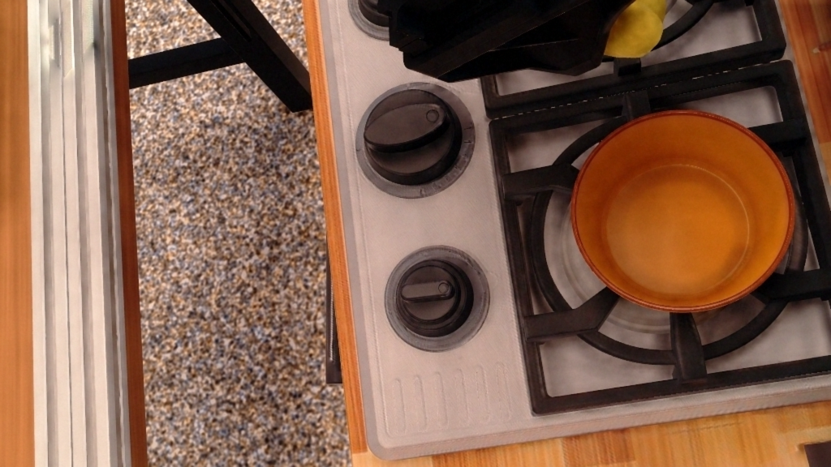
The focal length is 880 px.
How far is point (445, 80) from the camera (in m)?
0.274
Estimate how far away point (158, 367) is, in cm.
101.4
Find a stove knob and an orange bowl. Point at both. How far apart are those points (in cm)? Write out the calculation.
Stove knob: at (415, 145), depth ≈ 40.6 cm
Orange bowl: at (634, 217), depth ≈ 37.1 cm
Gap across the image ≈ 9.8 cm
Depth gap = 40.6 - 37.1 = 3.5 cm
Distance = √(gap across the image² + depth gap²) = √(9.8² + 3.5²) = 10.4 cm
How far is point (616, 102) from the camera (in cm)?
39.7
